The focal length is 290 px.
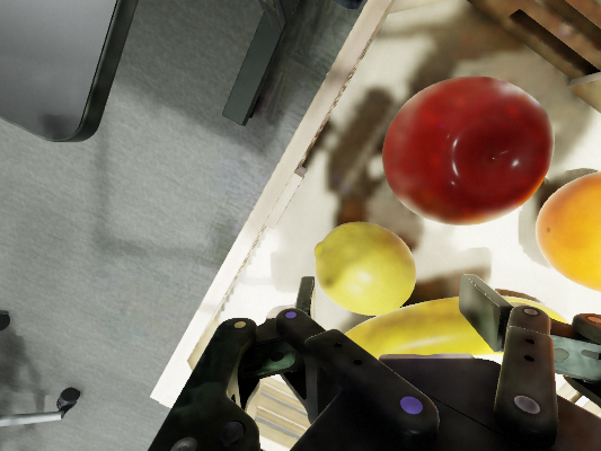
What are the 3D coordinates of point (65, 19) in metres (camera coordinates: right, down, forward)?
(-0.124, -0.110, 0.167)

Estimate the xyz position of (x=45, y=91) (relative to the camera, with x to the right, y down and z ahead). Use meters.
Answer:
(-0.142, -0.075, 0.177)

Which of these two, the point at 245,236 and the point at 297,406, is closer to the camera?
the point at 245,236

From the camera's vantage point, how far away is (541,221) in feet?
0.535

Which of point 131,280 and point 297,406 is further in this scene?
point 131,280

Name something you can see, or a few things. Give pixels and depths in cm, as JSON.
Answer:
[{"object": "orange fruit", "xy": [597, 236], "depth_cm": 13.4}, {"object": "round red fruit", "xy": [459, 161], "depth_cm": 11.6}, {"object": "yellow lemon", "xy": [342, 267], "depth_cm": 15.5}, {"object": "swivel chair", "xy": [64, 399], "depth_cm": 117.5}]

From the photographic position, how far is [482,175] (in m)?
0.118

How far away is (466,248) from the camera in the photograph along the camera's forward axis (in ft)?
0.644

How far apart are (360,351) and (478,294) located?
80 millimetres

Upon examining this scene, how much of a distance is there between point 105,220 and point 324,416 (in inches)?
45.35

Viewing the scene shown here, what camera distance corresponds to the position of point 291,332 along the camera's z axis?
0.339ft

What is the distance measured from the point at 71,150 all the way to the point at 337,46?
34.23 inches

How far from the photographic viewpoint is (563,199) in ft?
0.498

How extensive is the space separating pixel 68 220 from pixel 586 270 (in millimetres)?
1276

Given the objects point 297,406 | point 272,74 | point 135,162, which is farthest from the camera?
point 135,162

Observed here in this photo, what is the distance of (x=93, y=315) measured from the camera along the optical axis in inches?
44.43

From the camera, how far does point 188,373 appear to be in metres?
0.180

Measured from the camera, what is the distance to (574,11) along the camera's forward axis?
0.132 metres
